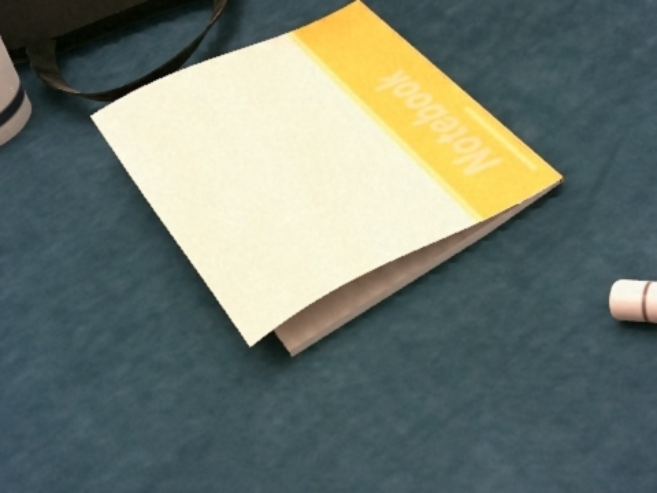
[request] Work out how far the spot at pixel column 597, row 197 is from the notebook seen at column 388, row 173.
[reply] 0.101 m.
[request] Which is more close to camera, the spot at pixel column 215, row 217 or the spot at pixel column 535, row 415?
[reply] The spot at pixel column 535, row 415.
[request] the notebook seen at column 388, row 173 or the spot at pixel column 274, row 18 nearer to camera
[reply] The notebook seen at column 388, row 173.
